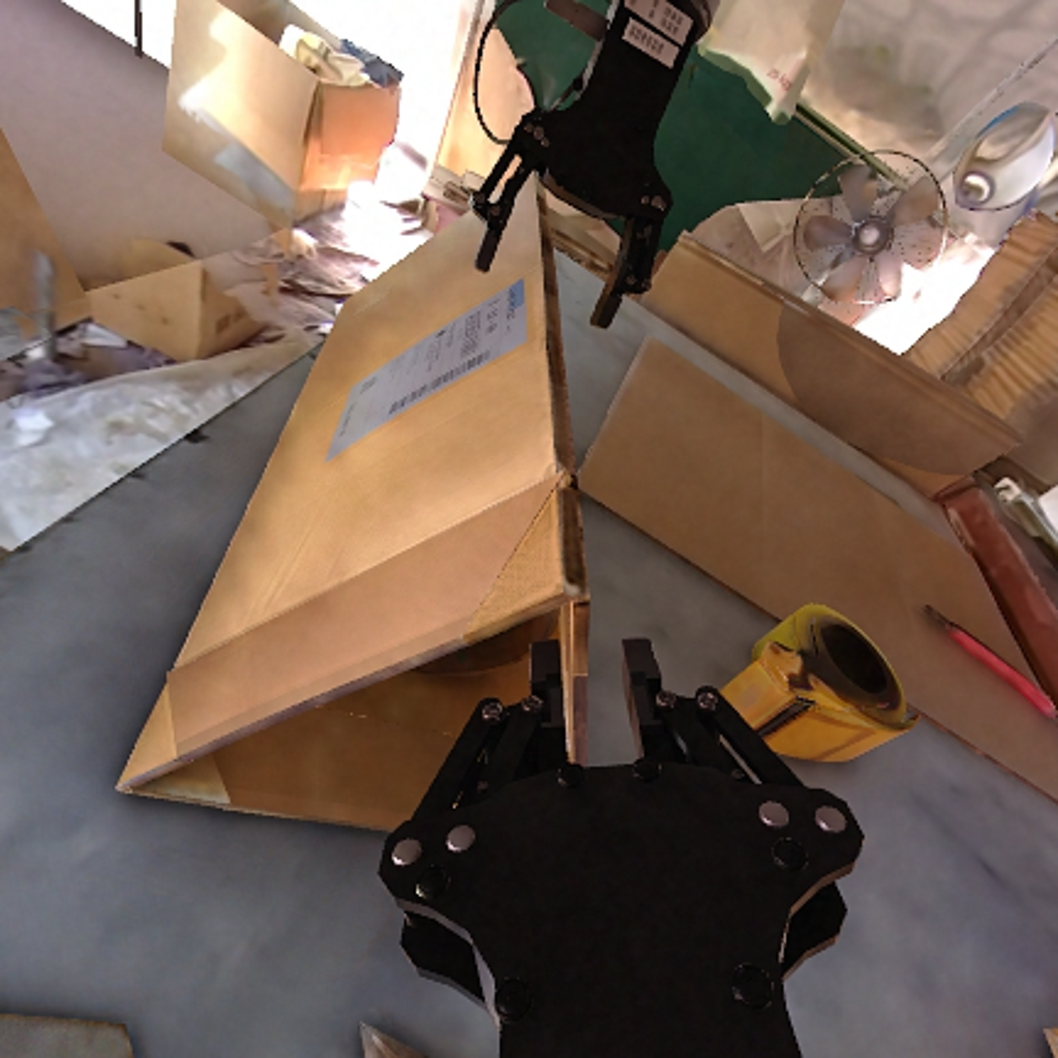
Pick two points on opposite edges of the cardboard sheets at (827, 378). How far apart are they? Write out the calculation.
True span ≈ 15.7 cm
Endpoints: (808, 411), (856, 331)
Span in the image = √((856 − 808)² + (411 − 331)²) = 93 px
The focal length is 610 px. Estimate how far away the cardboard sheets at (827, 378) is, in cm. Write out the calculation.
Depth = focal length × true span ÷ span in the image = 610 × 15.7 ÷ 93 = 103.0 cm
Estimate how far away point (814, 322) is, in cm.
96.9
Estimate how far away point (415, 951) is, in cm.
12.1
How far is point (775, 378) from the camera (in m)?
1.06
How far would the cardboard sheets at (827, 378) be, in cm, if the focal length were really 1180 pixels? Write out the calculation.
Depth = focal length × true span ÷ span in the image = 1180 × 15.7 ÷ 93 = 199.2 cm
